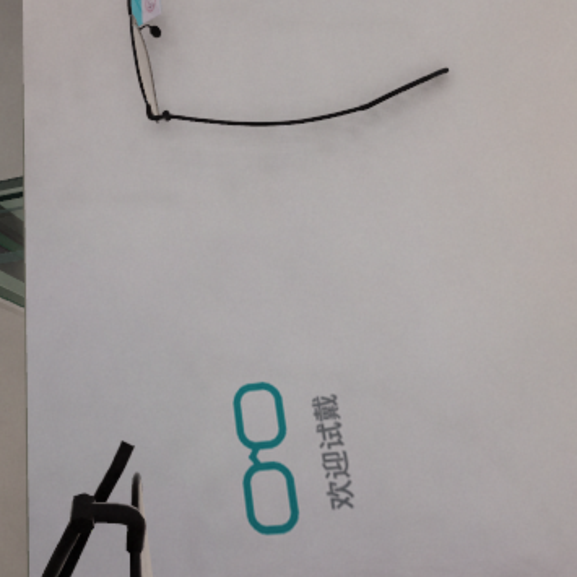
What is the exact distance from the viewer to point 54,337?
0.952 ft

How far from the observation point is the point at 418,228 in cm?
28.8

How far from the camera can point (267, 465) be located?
0.27 m

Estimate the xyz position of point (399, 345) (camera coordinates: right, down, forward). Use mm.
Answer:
(43, 22, 278)

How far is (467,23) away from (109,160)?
180 millimetres

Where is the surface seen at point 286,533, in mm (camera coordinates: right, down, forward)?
(-3, 94, 264)

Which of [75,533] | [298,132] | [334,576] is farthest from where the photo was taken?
[298,132]

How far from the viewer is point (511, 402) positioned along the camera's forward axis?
0.27m

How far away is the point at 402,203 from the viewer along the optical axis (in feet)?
0.96

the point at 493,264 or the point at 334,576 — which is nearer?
the point at 334,576

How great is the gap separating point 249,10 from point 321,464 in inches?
8.66

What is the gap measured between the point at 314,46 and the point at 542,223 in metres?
0.13

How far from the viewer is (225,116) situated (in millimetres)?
309

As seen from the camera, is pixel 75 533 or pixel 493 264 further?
pixel 493 264

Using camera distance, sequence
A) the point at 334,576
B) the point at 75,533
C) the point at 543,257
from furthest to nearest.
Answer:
the point at 543,257, the point at 334,576, the point at 75,533

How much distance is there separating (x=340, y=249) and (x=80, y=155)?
0.453 ft

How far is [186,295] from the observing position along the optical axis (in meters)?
0.29

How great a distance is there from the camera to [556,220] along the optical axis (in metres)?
0.28

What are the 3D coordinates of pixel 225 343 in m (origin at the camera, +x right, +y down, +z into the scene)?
(-0.028, 0.023, 0.283)

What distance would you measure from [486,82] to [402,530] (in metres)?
0.19

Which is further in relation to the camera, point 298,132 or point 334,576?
point 298,132

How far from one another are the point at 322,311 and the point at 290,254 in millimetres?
29

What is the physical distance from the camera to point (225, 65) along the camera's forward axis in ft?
1.04
